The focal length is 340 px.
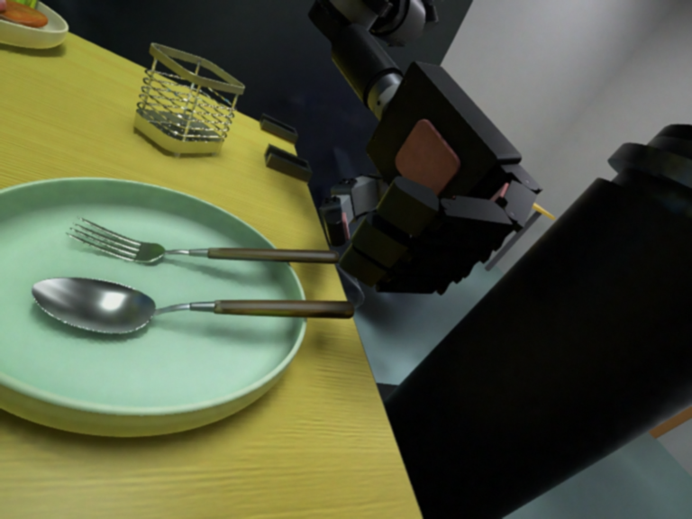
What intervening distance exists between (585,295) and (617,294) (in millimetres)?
19

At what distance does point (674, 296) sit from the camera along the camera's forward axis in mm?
220

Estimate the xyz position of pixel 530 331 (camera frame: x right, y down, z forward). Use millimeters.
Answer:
(150, 58, 279)

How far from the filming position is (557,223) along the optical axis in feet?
1.004

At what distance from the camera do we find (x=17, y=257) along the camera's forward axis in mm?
214

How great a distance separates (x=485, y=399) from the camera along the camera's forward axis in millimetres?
300

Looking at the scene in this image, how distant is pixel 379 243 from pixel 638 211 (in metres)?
0.180

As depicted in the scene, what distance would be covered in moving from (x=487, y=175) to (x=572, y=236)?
0.272 ft

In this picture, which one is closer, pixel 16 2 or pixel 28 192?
pixel 28 192

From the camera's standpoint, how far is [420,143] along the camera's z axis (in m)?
0.323

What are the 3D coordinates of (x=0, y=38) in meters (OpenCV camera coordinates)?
(-0.412, -0.264, 0.409)

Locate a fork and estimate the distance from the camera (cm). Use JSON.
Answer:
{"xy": [156, 250], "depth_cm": 27.2}

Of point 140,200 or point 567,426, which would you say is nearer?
point 567,426

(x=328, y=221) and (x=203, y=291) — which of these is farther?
(x=328, y=221)

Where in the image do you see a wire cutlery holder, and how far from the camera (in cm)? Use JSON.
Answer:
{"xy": [196, 132], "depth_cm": 50.0}

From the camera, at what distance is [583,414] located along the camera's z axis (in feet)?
0.854

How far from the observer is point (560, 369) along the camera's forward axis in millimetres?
262

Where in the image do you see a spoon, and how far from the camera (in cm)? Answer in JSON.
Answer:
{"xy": [122, 304], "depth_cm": 22.3}

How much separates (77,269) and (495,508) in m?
0.404

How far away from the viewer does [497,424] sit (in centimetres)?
29.3
